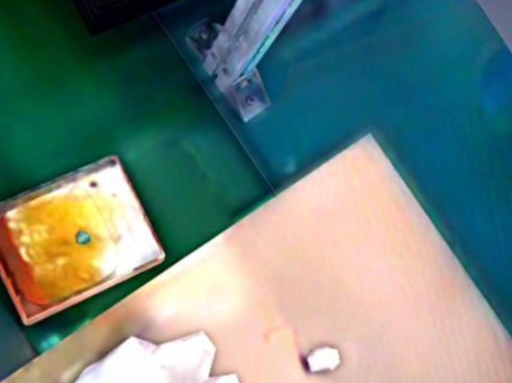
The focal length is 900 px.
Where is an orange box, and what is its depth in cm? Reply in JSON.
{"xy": [128, 226], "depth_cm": 93.6}
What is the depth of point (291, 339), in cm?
95.6
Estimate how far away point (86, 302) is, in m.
0.917
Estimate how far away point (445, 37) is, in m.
1.058
